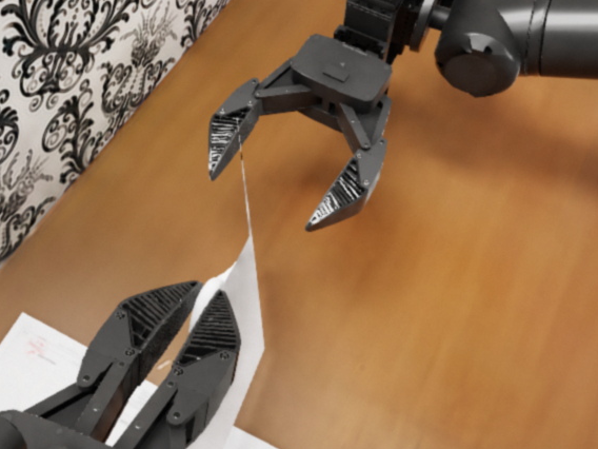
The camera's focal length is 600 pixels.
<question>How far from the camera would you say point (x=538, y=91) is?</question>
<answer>The depth is 772 millimetres.</answer>
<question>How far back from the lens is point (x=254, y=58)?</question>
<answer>I'd say 779 millimetres.</answer>
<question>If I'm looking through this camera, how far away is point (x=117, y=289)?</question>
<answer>610 millimetres, roughly.</answer>
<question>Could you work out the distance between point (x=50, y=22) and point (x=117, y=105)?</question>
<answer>That's roughly 179 millimetres.</answer>
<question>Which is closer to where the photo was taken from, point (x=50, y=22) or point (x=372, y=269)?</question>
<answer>Point (x=50, y=22) sits closer.</answer>
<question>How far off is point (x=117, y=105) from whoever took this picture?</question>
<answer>The depth is 679 millimetres.</answer>
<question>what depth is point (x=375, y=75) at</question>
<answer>Point (x=375, y=75) sits about 503 millimetres away.</answer>
